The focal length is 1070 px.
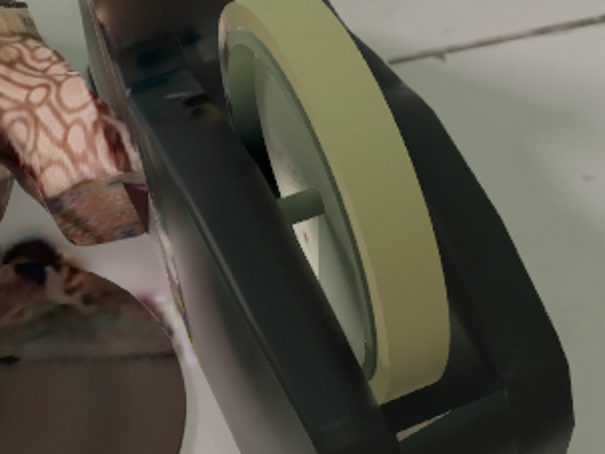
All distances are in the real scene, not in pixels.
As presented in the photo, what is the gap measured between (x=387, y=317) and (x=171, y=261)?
8.3 cm

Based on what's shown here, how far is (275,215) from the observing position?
207mm

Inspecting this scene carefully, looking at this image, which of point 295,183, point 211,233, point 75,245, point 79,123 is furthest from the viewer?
point 75,245

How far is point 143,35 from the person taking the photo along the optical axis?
0.839 feet

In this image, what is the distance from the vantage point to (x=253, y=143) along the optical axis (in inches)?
9.76

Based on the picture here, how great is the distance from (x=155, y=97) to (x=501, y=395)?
105mm

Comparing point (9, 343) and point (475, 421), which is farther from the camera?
point (9, 343)

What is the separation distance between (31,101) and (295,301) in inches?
4.15

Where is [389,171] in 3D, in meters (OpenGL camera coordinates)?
(0.014, 0.009, -0.177)

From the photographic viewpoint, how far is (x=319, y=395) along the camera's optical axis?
0.614 feet

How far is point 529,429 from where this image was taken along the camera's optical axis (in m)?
0.19

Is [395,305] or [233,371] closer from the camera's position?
[395,305]

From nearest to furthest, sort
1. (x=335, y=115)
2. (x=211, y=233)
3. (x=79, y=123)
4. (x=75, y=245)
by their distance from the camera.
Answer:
(x=335, y=115), (x=211, y=233), (x=79, y=123), (x=75, y=245)

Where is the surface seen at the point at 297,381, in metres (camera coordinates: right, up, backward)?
(-0.001, -0.027, -0.188)

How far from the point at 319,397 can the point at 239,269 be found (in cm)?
2.9

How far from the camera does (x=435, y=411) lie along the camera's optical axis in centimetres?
23.3

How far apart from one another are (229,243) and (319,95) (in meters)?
0.04

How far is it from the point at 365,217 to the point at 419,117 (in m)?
0.05

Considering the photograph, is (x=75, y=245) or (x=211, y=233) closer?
(x=211, y=233)

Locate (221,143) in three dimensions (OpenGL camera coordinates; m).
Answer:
(-0.017, 0.018, -0.223)

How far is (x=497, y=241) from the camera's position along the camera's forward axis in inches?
7.97

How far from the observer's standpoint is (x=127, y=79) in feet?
0.82

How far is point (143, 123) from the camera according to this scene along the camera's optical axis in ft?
0.77
